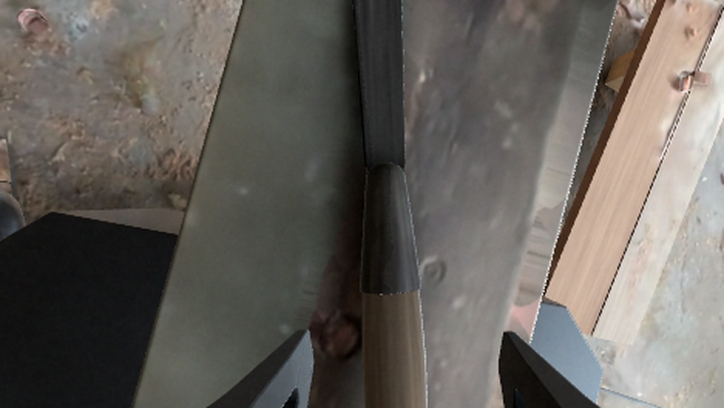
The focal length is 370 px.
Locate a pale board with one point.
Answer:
[635,258]

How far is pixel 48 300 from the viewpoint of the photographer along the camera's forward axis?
32.8 centimetres

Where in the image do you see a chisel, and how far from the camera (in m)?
(395,350), 0.142 m

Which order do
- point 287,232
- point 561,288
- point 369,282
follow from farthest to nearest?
point 561,288, point 287,232, point 369,282

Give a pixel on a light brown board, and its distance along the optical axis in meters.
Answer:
(587, 268), 0.515 meters

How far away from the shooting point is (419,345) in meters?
0.15

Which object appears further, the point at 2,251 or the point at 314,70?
the point at 2,251

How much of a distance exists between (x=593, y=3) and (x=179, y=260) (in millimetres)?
233

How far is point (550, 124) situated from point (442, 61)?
6.3 centimetres

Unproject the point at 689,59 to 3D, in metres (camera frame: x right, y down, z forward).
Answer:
(0.510, -0.225, 0.528)

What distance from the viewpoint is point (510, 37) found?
0.18 metres

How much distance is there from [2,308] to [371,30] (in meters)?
0.37

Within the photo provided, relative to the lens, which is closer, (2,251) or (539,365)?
(539,365)

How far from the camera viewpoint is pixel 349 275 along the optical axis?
0.560 feet

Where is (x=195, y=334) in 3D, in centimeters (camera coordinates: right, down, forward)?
(-7.0, 5.6, 16.5)

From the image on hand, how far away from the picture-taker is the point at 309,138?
0.555 ft

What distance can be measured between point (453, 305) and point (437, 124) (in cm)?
8.8

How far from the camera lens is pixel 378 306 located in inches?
5.72

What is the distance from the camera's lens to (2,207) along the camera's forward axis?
1.658 feet

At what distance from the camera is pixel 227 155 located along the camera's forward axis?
166 millimetres
